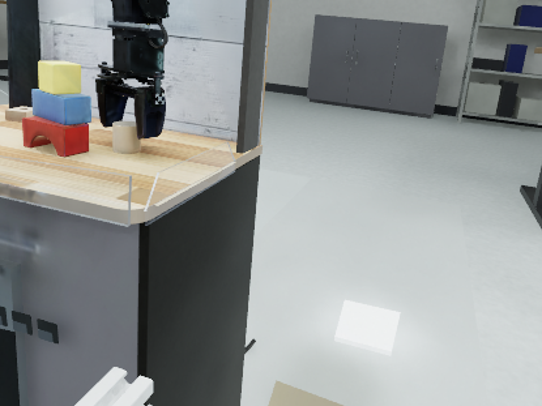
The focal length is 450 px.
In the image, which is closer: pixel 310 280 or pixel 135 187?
pixel 135 187

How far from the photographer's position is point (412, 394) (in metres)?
0.95

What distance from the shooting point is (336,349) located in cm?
106.4

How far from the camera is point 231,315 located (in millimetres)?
587

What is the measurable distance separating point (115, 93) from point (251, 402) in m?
0.66

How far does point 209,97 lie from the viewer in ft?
1.84

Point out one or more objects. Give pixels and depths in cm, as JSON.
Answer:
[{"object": "red arch block", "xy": [52, 131], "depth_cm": 44.7}, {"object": "yellow block", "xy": [64, 73], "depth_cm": 44.3}]

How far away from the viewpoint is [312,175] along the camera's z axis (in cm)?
227.5

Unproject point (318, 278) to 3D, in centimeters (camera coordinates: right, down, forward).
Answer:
(13.9, 21.3, 134.4)

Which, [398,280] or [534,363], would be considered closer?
[534,363]

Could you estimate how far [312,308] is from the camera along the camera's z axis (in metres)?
1.20

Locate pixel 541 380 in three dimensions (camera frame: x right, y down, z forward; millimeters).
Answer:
(591, 382, 1012)

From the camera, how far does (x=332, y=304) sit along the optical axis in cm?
122.5

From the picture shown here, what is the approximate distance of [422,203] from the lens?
2020 millimetres

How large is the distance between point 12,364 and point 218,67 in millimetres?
369

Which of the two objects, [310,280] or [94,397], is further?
[310,280]

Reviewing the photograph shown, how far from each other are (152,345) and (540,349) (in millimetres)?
1054

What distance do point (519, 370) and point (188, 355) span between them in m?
0.87
